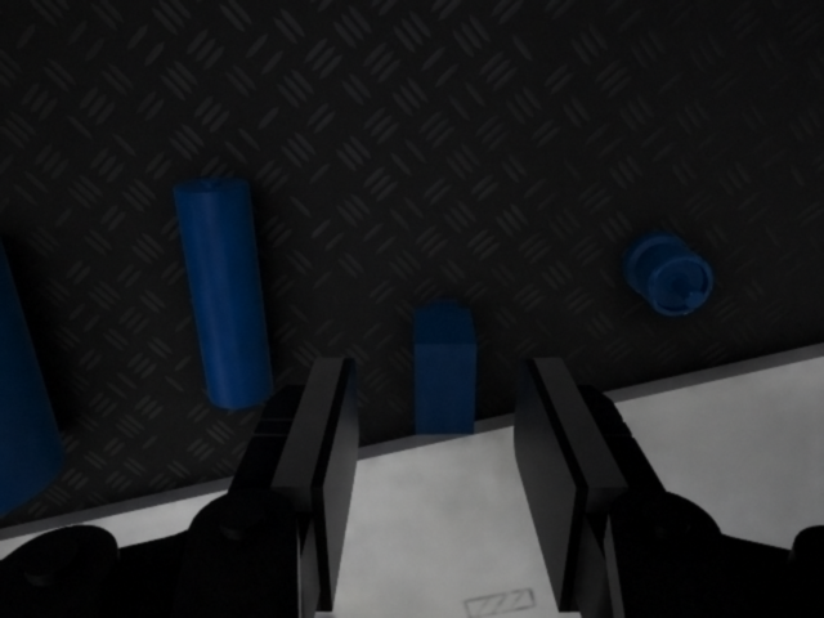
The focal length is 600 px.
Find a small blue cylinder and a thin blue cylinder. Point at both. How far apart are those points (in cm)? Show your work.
Small blue cylinder: at (664, 264), depth ≈ 12.0 cm
Thin blue cylinder: at (215, 298), depth ≈ 12.4 cm
Difference in the image plane ≈ 9.2 cm
Depth difference = 12.4 - 12.0 = 0.4 cm
Distance = √(difference in the image plane² + depth difference²) = √(9.2² + 0.4²) = 9.2 cm
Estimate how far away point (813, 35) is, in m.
0.118
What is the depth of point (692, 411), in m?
0.145
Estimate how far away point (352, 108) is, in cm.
12.4
